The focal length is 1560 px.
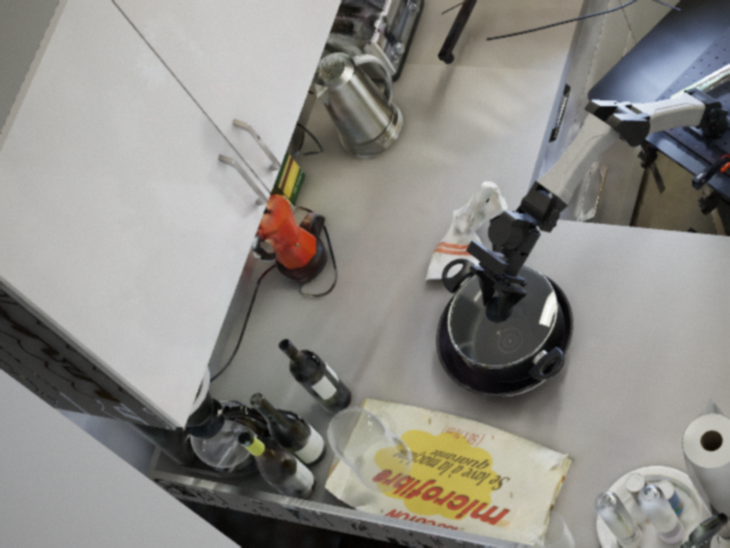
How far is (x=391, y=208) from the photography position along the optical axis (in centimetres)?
374.7

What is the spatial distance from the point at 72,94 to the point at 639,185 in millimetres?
2247

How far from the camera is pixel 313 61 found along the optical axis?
3357 mm

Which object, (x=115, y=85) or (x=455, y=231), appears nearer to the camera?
(x=115, y=85)

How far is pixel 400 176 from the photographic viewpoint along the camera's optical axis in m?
3.781

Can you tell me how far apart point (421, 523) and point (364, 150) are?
1.023 meters

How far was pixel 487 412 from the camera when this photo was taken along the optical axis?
133.72 inches

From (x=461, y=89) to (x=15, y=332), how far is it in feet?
4.837

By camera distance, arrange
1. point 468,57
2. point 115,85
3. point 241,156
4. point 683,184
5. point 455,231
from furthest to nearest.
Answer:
point 683,184 → point 468,57 → point 455,231 → point 241,156 → point 115,85

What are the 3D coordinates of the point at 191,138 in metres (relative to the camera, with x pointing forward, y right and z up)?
(2.975, -0.332, 0.258)

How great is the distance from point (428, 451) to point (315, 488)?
0.271 m

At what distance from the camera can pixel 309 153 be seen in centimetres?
390.7

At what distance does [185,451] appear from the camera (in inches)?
139.25

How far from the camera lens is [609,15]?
4.103 m

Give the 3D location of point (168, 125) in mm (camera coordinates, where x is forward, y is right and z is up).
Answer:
(2903, -367, 278)

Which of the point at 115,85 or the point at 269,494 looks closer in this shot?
the point at 115,85

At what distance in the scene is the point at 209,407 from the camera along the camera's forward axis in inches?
132.22
